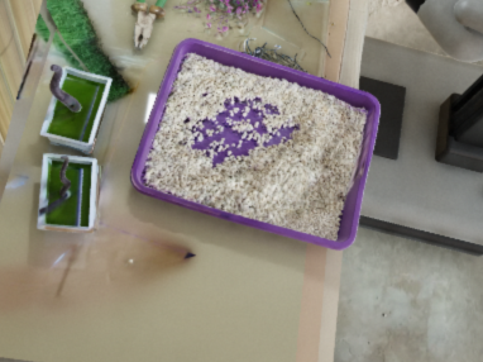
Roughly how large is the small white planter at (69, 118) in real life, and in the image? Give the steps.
Physical span ≈ 10.8 cm
Opposite edges: (62, 145), (83, 71)
Span in the image = sqrt((83 - 62)^2 + (145 - 71)^2) = 77 px
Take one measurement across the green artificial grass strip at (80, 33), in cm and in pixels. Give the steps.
Physical span ≈ 4.8 cm
Opposite edges: (65, 42), (93, 27)
Span in the image = sqrt((93 - 65)^2 + (42 - 27)^2) = 32 px
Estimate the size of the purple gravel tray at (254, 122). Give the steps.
Physical span ≈ 32.1 cm
Opposite edges: (150, 110), (366, 178)
Span in the image = sqrt((366 - 150)^2 + (178 - 110)^2) = 226 px
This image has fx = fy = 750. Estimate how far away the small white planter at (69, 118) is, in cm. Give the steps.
Distance = focal length * physical span / span in the image = 750 * 10.8 / 77 = 105.2 cm
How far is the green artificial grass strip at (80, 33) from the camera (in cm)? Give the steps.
Distance = focal length * physical span / span in the image = 750 * 4.8 / 32 = 112.5 cm
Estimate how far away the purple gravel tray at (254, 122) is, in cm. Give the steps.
Distance = focal length * physical span / span in the image = 750 * 32.1 / 226 = 106.5 cm
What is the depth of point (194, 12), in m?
1.192
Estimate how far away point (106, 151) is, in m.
1.077
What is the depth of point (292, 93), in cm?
113.2
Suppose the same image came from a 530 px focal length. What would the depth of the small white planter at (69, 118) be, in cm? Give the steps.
Distance = focal length * physical span / span in the image = 530 * 10.8 / 77 = 74.3 cm
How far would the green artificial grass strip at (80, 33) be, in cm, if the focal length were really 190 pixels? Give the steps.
Distance = focal length * physical span / span in the image = 190 * 4.8 / 32 = 28.5 cm
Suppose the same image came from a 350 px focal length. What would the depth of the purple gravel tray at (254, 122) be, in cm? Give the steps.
Distance = focal length * physical span / span in the image = 350 * 32.1 / 226 = 49.7 cm
